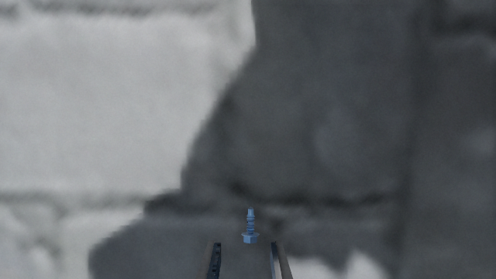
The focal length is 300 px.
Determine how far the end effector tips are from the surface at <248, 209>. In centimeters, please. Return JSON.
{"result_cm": 2.4}
